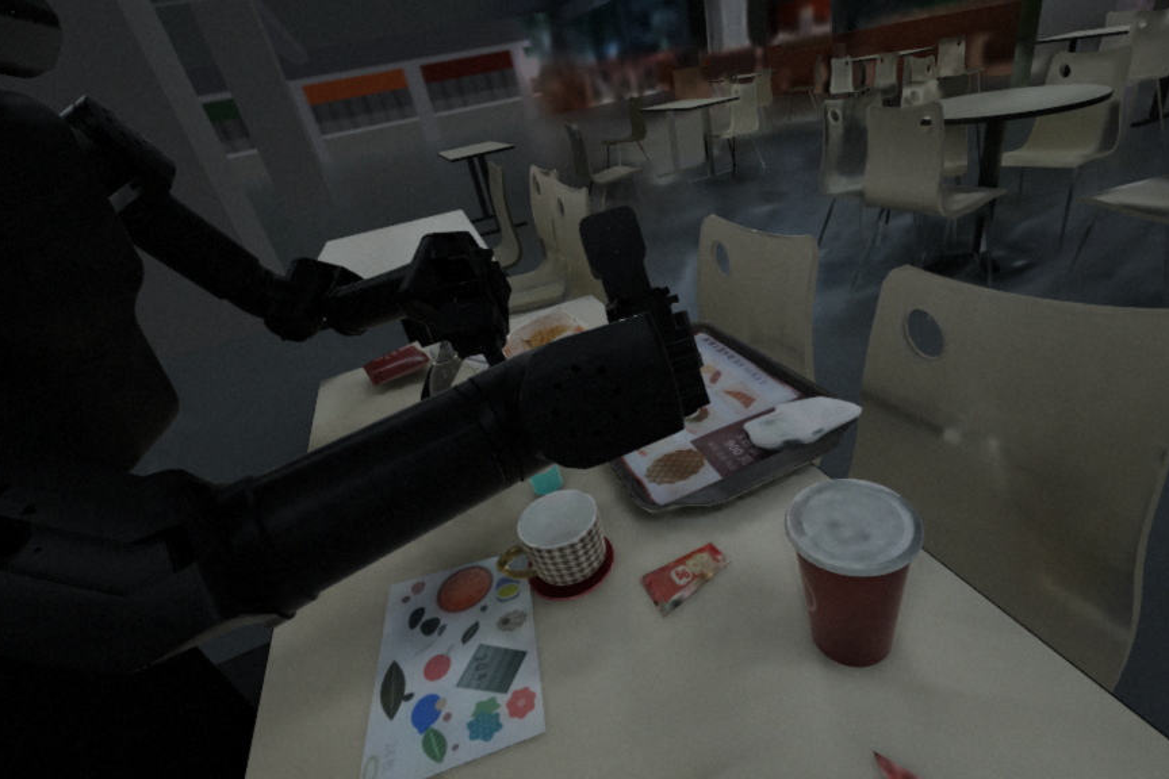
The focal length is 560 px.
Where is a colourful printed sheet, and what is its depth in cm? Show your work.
Position in the image: (448, 626)
Opposite edges: (376, 676), (538, 658)
Size in the image = sqrt((538 - 376)^2 + (676 - 658)^2) = 163 px
Actual size ≈ 15.0 cm
Distance from the camera = focal length * actual size / size in the image = 560 * 15.0 / 163 = 51.5 cm
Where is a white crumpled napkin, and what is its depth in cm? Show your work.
Position in the image: (784, 426)
Opposite edges: (749, 436), (857, 405)
Size in the image = sqrt((857 - 749)^2 + (436 - 405)^2) = 112 px
Actual size ≈ 13.1 cm
Distance from the camera = focal length * actual size / size in the image = 560 * 13.1 / 112 = 65.5 cm
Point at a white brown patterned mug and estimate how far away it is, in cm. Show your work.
Position in the image: (562, 559)
Opposite edges: (541, 578), (585, 492)
Size in the image = sqrt((585 - 541)^2 + (578 - 492)^2) = 97 px
Actual size ≈ 9.1 cm
Distance from the camera = focal length * actual size / size in the image = 560 * 9.1 / 97 = 52.5 cm
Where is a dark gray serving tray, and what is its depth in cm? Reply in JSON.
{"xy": [828, 442], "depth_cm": 62.3}
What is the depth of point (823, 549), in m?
0.37
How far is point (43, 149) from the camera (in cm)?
52.2
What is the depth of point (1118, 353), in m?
0.60
